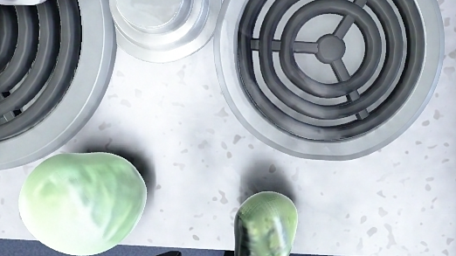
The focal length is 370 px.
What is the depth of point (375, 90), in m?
0.188
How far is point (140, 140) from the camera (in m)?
0.207
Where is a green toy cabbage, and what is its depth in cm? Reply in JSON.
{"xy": [112, 199], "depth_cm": 16.8}
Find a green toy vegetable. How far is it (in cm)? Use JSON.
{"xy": [253, 224], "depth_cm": 17.0}
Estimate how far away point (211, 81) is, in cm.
20.3
